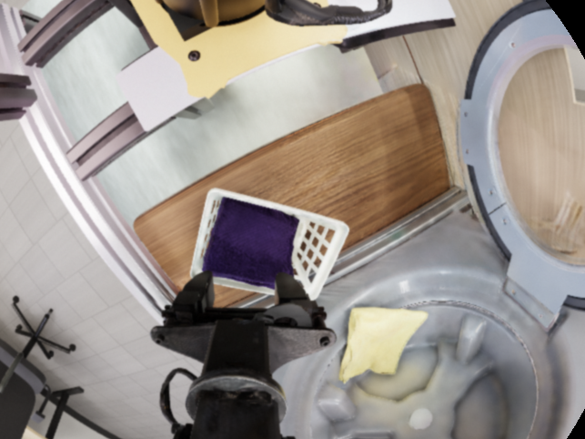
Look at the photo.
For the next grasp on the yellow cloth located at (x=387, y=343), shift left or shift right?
Right, as far as I can tell.

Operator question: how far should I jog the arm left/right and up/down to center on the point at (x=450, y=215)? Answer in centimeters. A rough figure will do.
The offset is 28 cm to the right and 3 cm up.

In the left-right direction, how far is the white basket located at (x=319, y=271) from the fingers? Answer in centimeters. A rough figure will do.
That's 8 cm to the right.

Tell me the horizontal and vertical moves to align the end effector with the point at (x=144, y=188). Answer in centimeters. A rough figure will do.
Shift it 19 cm to the left and 5 cm up.

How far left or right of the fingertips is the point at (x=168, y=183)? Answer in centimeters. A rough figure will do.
Just about 14 cm to the left.

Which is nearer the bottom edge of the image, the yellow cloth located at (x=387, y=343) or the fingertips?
The yellow cloth located at (x=387, y=343) is closer to the bottom edge than the fingertips.

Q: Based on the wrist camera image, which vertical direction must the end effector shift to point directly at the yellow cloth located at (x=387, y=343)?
Shift down, then it points at the yellow cloth located at (x=387, y=343).

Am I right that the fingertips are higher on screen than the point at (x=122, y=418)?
Yes.

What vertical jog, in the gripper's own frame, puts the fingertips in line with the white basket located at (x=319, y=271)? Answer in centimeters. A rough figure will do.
The up/down move of the end effector in its own frame that lines it up with the white basket located at (x=319, y=271) is 3 cm down.

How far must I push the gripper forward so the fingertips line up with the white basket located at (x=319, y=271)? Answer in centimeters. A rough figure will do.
9 cm ahead.

